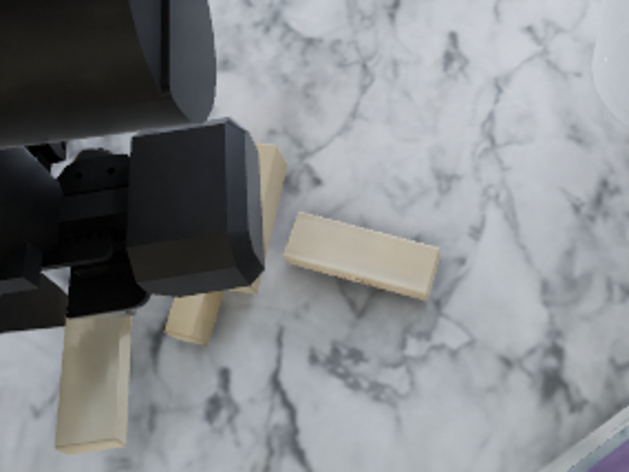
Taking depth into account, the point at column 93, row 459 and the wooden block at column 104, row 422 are 57mm apart.
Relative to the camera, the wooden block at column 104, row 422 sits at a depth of 322mm.
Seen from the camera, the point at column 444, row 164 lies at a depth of 379mm.
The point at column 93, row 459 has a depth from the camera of 369mm.
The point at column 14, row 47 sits 154mm from the camera.
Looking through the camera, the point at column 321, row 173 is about 392mm away.
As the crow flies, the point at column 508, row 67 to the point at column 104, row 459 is 290mm.
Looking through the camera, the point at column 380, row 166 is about 386mm away.
